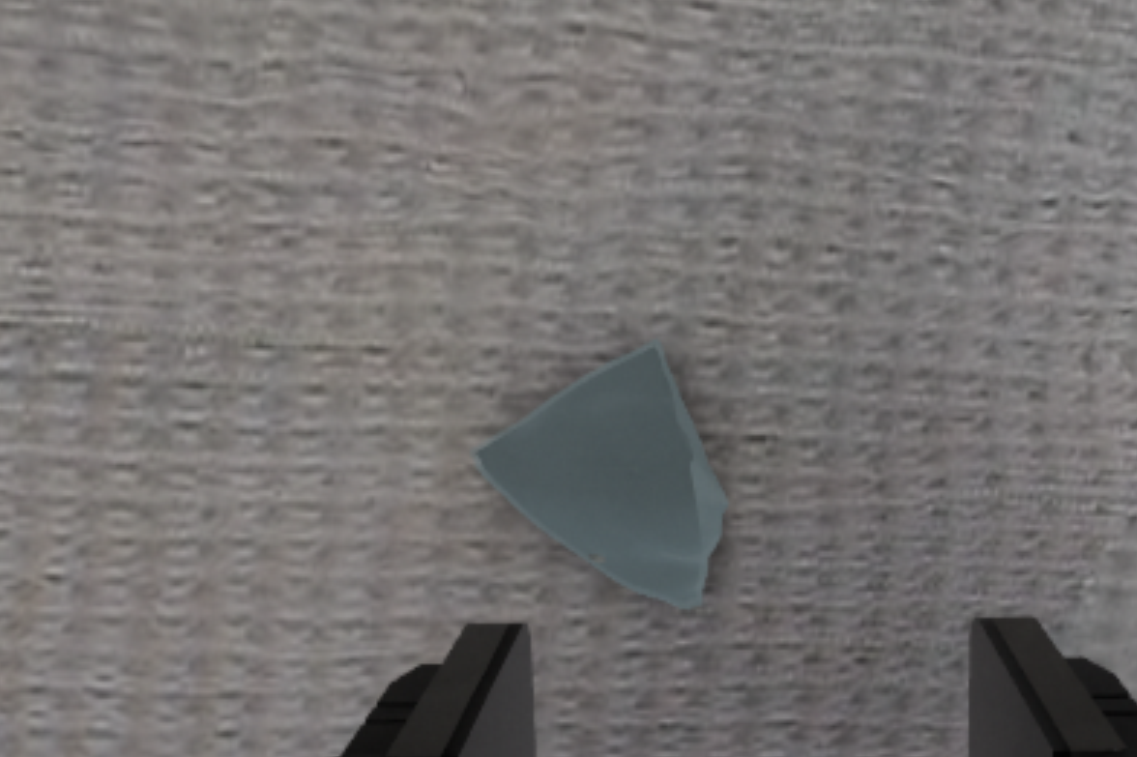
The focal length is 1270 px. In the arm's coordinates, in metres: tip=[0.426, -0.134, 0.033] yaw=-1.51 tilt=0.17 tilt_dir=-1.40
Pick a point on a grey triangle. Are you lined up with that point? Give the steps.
Grey triangle: at (622, 509)
Spot straight below the gripper: (663, 511)
Offset right in the image ≈ -0.007 m
Offset up in the image ≈ -0.001 m
Image right, in the arm's axes = (cos(yaw), sin(yaw)) = (cos(-1.51), sin(-1.51)) = (0.061, -0.998)
Image up, in the arm's axes = (-sin(yaw), cos(yaw)) = (0.998, 0.061)
Move = offset right × image right + offset up × image up = -0.007 × (0.061, -0.998) + (-0.001) × (0.998, 0.061) = (-0.001, 0.007) m
Target = tip + move = (0.426, -0.134) + (-0.001, 0.007) = (0.425, -0.127) m
Distance to move = √((-0.001)² + 0.007²) = 0.007 m
Lined up (within 0.02 m)? 0.007 < 0.02, so yes
